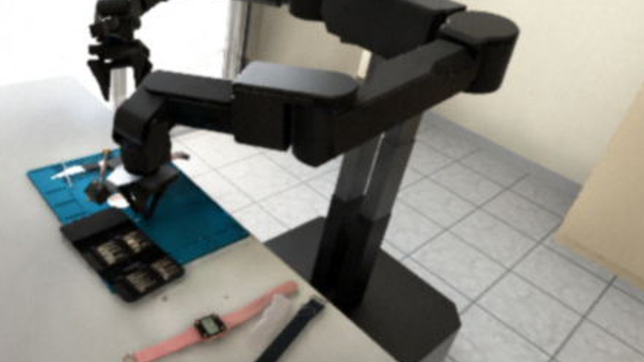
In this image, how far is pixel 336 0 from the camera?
1036 millimetres

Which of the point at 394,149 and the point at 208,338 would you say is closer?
the point at 208,338

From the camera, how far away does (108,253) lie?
749 mm

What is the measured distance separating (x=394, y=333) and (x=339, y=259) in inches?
10.21

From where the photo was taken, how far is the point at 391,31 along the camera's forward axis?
96.9 centimetres

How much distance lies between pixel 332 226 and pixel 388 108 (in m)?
0.74

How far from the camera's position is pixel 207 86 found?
2.358 ft

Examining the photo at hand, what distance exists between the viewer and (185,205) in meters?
0.89

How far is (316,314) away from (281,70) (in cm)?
35.6

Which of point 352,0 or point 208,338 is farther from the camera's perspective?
point 352,0

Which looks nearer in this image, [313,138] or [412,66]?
[313,138]

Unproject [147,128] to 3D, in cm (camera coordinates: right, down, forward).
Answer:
(-25.3, -7.6, 71.6)

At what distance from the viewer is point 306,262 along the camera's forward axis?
166.3 centimetres

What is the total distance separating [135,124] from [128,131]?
0.02 metres

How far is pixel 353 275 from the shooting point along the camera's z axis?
1.42 m

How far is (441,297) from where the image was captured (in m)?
1.66

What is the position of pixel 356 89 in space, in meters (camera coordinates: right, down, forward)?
(0.045, -0.120, 0.674)
